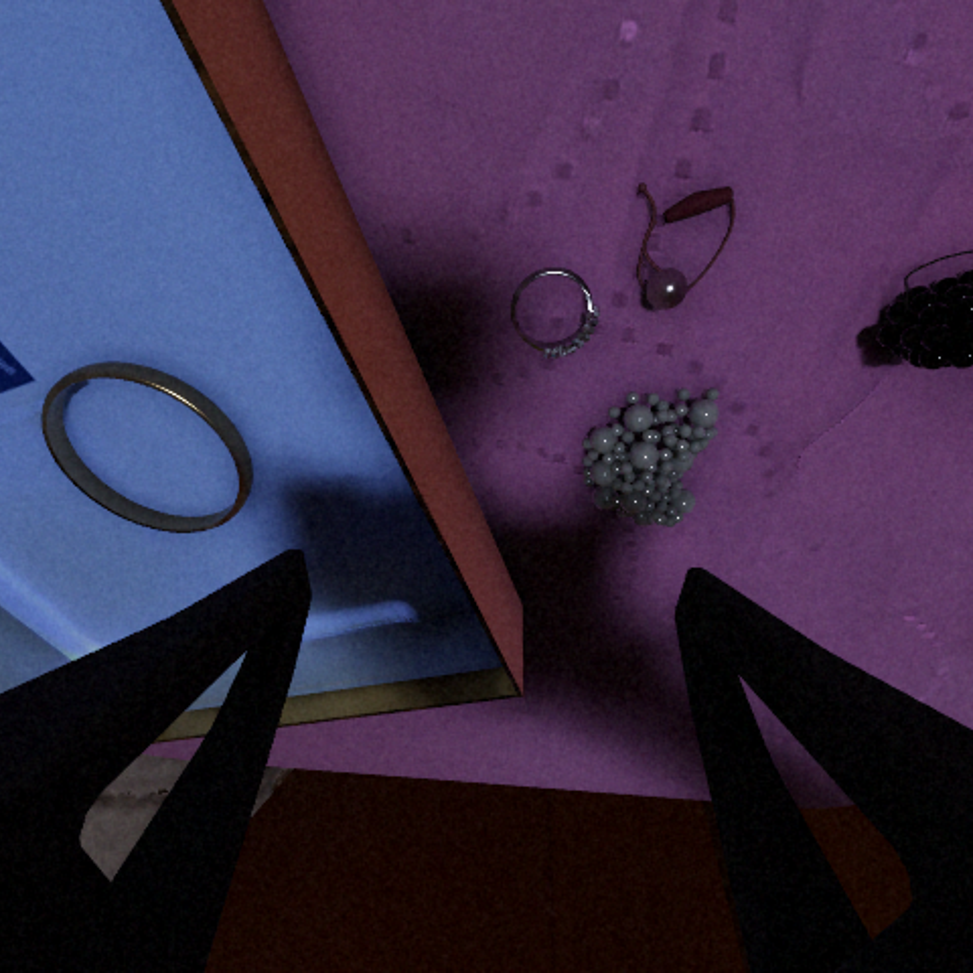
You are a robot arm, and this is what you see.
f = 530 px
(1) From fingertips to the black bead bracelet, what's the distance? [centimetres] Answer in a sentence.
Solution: The distance from the fingertips to the black bead bracelet is 11.9 cm.
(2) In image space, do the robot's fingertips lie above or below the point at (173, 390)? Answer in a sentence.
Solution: The robot's fingertips appear below the point at (173, 390) in the 2D image.
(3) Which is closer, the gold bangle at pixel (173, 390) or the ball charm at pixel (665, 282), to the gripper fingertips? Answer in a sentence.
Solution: Between the gold bangle and the ball charm at pixel (665, 282), the closer to the fingers is the ball charm.
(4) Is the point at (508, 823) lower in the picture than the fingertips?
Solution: Yes.
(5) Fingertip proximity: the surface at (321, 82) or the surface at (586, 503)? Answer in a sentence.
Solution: Out of the surface at (321, 82) and the surface at (586, 503), the TCP is closer to the surface at (586, 503).
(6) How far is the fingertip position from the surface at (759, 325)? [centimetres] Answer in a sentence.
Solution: The separation between the fingertips and the surface at (759, 325) measures 10.2 cm.
